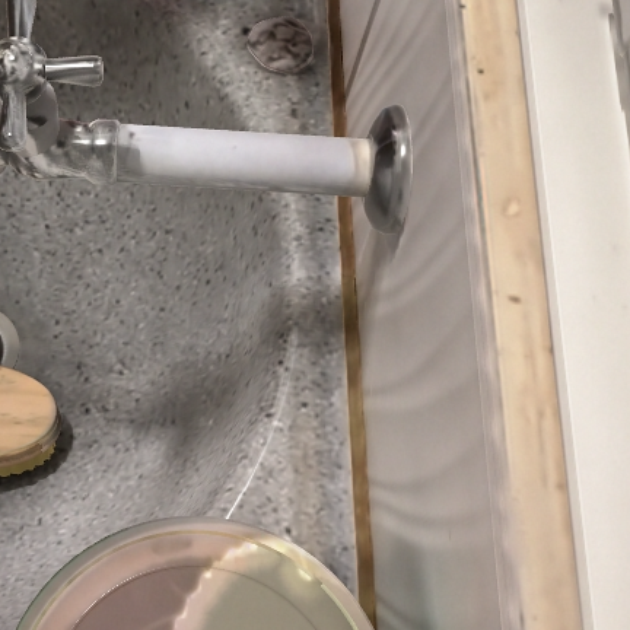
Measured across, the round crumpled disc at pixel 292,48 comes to 3 cm.
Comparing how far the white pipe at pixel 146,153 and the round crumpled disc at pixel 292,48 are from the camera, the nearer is the white pipe.
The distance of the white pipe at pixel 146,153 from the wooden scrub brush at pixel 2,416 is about 27 cm.
